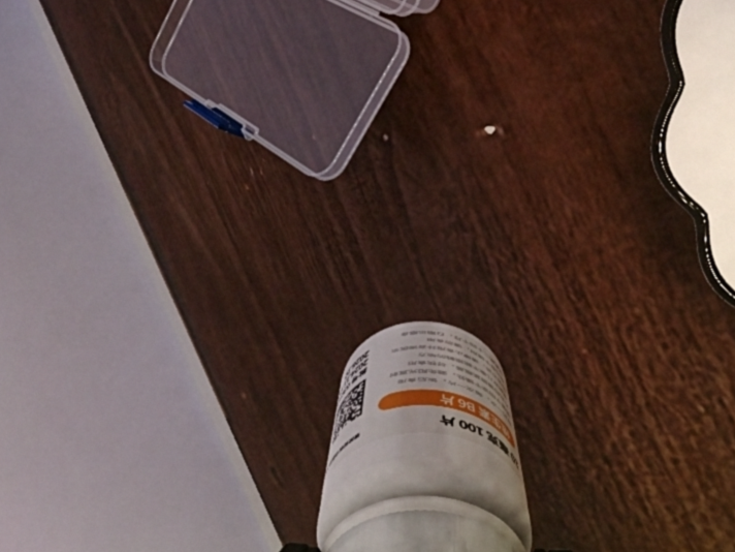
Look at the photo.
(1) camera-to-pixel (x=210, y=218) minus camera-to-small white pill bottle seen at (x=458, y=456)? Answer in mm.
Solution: ~308 mm
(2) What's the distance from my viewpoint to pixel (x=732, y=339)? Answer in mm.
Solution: ~211 mm
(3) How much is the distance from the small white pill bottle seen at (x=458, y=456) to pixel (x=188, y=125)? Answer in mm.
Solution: ~338 mm
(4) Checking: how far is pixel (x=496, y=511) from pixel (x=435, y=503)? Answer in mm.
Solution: ~11 mm
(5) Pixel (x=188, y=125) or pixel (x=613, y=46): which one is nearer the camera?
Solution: pixel (x=613, y=46)
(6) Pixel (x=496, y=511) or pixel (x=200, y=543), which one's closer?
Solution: pixel (x=496, y=511)
